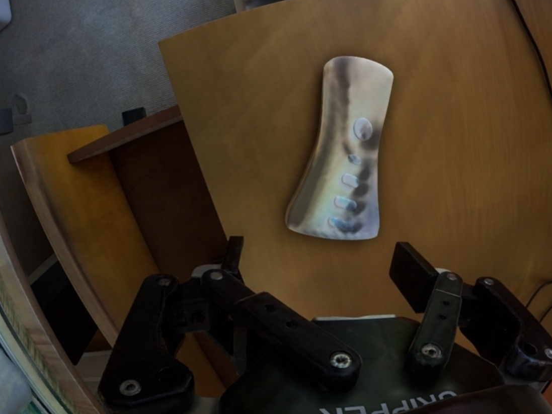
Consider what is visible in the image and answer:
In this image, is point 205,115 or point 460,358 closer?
point 460,358

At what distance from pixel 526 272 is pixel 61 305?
58.2 cm

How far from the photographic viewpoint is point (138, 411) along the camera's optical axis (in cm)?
5.2

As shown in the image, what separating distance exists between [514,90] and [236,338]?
28.0 cm

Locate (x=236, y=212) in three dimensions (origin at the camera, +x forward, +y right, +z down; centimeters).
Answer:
(21.2, -2.7, 0.3)

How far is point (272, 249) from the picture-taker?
0.223 meters

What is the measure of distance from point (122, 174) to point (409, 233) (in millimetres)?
385

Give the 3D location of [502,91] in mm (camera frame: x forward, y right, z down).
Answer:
(195, 190, -96)

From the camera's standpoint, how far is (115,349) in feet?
0.217

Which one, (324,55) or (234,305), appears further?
(324,55)

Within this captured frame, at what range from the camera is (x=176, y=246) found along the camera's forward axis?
452mm

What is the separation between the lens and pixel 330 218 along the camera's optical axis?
0.636 ft

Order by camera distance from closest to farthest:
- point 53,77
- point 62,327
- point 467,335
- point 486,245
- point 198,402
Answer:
point 198,402, point 467,335, point 486,245, point 62,327, point 53,77

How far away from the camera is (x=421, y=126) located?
20.2cm

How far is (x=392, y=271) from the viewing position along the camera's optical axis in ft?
0.517

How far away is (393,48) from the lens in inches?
7.23

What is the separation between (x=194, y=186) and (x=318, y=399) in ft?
1.286

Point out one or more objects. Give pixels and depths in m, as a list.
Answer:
- white controller [326,188]: 0.189 m
- black cable [517,8]: 0.168 m
